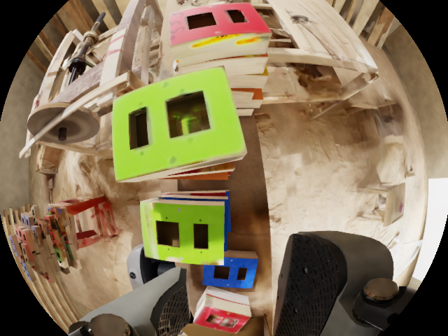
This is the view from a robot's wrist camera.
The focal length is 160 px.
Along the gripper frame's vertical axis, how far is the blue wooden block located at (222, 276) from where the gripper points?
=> down by 7.1 inches
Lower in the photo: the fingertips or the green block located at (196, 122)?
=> the fingertips
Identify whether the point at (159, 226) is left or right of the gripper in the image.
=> left
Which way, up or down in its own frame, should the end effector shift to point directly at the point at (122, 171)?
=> up
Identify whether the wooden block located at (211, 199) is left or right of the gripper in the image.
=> left
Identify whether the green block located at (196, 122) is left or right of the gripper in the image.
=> left
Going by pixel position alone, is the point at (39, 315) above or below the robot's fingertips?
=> below
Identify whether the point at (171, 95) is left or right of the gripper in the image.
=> left
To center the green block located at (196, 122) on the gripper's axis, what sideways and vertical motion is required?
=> left by 1.3 inches and up by 4.1 inches
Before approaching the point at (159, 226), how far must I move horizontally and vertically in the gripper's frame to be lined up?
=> left by 4.0 inches and down by 0.9 inches
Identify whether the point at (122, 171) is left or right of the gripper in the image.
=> left
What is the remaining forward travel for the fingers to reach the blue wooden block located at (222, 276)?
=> about 10.8 inches
